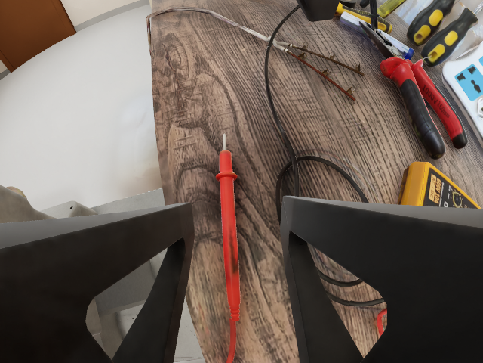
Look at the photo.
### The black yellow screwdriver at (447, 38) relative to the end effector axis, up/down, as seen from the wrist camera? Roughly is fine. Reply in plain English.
About 14 cm up.

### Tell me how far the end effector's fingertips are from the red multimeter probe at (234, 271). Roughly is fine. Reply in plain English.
4 cm in a straight line.

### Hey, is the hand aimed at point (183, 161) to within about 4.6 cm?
yes

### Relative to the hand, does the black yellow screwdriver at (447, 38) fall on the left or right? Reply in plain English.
Should be right.

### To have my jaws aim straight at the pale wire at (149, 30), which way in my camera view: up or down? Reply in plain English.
Camera frame says up.

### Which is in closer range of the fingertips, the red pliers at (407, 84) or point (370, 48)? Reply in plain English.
That would be the red pliers at (407, 84).

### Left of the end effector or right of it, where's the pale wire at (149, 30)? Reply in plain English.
From what I can see, left.

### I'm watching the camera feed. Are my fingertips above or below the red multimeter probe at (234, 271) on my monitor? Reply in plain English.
The fingertips appear above the red multimeter probe at (234, 271) in the picture.

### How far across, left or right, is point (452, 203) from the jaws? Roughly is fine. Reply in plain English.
Approximately 14 cm right.

